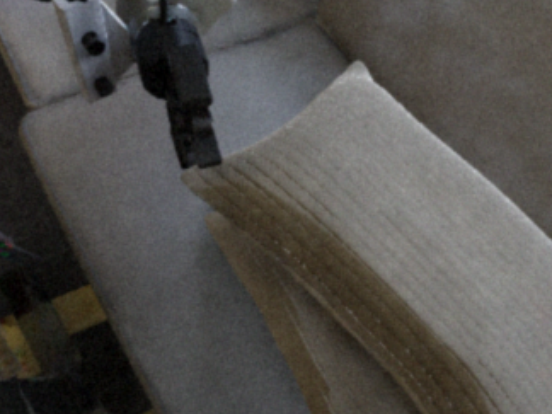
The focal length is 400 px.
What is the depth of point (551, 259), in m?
0.365
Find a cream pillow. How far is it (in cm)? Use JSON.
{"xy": [426, 287], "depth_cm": 33.1}
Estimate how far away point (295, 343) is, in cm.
46.9
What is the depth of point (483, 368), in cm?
30.3
